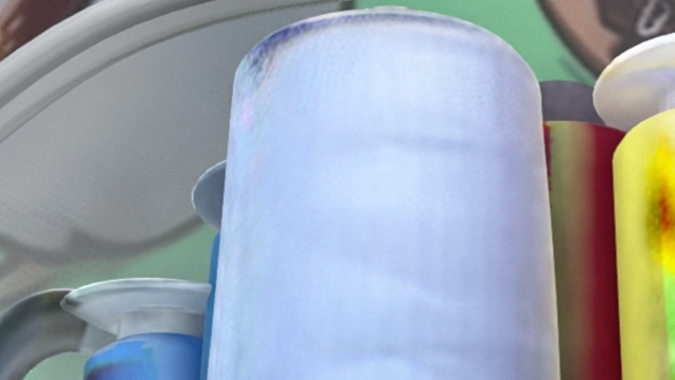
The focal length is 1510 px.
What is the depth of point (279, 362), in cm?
11.6
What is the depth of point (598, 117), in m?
0.156
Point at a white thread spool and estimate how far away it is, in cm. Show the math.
Location: (408, 252)
Endpoints: (215, 297), (556, 297)
Size in pixels = 556 - 215 = 341 px
Actual size ≈ 2.8 cm
Distance = focal length * actual size / size in pixels = 1510 * 2.8 / 341 = 12.4 cm
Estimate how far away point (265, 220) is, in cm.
12.5
